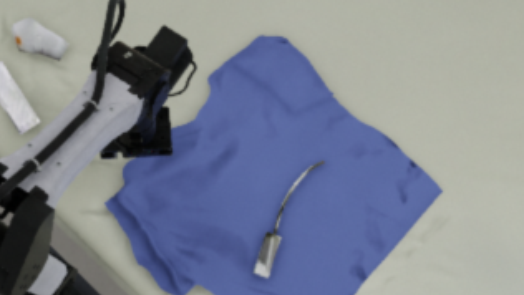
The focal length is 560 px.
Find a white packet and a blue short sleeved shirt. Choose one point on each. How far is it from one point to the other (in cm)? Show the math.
White packet: at (25, 32), depth ≈ 100.2 cm
Blue short sleeved shirt: at (216, 236), depth ≈ 96.3 cm
Offset across the image ≈ 49.4 cm
Depth offset = 100.2 - 96.3 = 3.9 cm
Total distance = sqrt(offset across the image^2 + depth offset^2) = sqrt(49.4^2 + 3.9^2) = 49.6 cm
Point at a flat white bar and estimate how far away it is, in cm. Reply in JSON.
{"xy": [0, 83], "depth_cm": 98.6}
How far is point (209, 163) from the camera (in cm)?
97.6
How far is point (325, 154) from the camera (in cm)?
101.3
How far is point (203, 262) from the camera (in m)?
0.954
